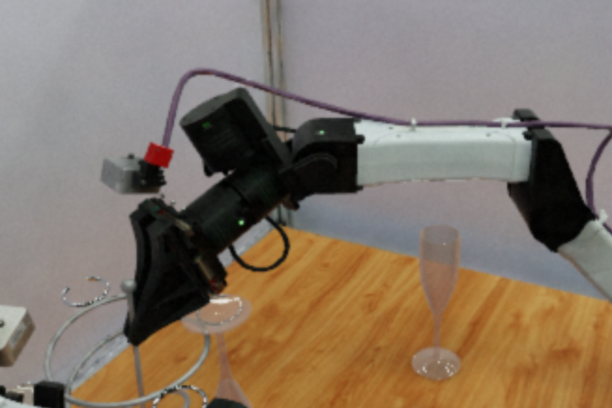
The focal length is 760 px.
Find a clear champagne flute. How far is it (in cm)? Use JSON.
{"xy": [433, 367], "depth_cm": 106.8}
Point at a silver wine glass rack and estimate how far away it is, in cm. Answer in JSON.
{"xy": [173, 388], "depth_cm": 67.8}
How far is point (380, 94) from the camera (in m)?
1.348
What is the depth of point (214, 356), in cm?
109.4
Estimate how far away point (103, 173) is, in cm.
69.1
